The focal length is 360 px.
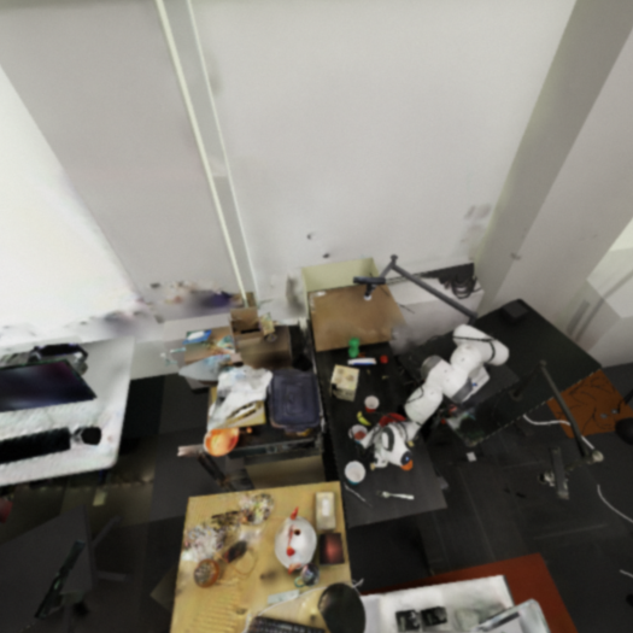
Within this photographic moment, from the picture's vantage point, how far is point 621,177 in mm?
1868

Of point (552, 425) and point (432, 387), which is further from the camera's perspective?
point (552, 425)

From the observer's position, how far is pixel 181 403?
9.738ft

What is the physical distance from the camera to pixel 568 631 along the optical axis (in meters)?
1.988

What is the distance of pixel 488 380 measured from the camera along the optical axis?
1966mm

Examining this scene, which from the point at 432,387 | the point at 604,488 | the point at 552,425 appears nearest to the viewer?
the point at 432,387

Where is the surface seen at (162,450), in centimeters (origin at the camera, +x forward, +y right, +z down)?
(272.3, -115.3, 101.1)

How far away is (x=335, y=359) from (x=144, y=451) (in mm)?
1644

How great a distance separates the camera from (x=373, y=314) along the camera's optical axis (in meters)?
2.287

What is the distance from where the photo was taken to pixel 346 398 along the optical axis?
6.958 feet

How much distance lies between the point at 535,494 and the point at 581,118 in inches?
89.58

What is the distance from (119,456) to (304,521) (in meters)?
1.774

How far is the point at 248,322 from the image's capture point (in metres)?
2.152

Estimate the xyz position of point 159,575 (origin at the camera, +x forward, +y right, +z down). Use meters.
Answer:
(2.225, -0.959, 1.596)

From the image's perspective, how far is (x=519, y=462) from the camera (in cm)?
257.4

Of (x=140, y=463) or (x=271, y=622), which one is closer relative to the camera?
(x=271, y=622)

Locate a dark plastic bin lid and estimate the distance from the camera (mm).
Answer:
(287, 396), 2008 mm

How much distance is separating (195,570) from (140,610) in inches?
39.51
